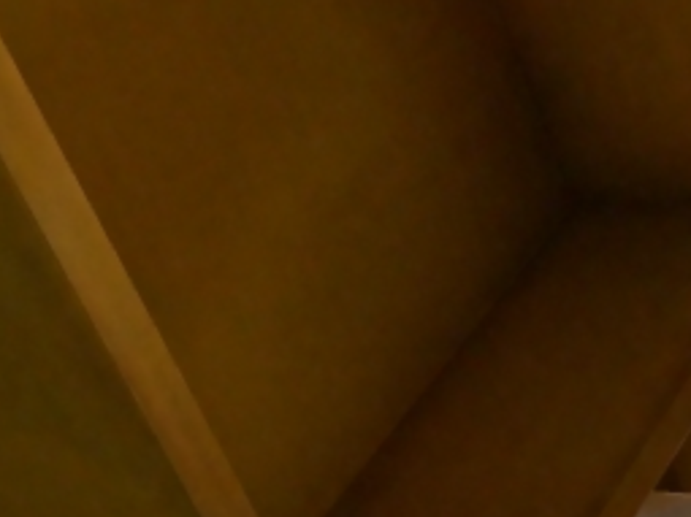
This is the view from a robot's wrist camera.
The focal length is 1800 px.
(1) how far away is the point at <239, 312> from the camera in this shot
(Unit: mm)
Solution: 254 mm
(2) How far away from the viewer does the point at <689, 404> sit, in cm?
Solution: 26.3 cm
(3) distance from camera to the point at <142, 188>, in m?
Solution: 0.239 m
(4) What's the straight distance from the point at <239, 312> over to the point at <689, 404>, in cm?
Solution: 6.7 cm
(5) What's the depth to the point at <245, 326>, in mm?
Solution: 255 mm
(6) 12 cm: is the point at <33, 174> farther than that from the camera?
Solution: yep
